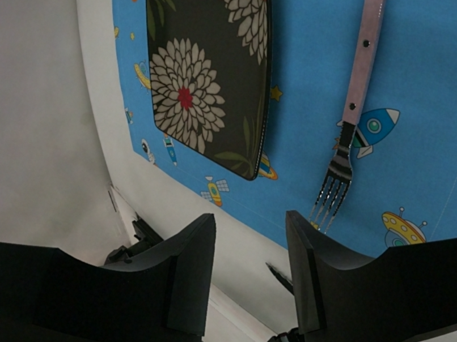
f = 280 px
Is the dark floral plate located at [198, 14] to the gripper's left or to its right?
Left, judging by the image.
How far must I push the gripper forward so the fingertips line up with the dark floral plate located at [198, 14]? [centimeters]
The dark floral plate located at [198, 14] is 20.7 centimeters ahead.
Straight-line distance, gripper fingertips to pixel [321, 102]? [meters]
0.116 meters.
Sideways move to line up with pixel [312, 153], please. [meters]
It comes to 0.052 meters to the right.
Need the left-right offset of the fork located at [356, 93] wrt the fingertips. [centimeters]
That's 7.3 centimeters to the right.
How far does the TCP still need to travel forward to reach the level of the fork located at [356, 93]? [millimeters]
Estimated 78 millimeters.
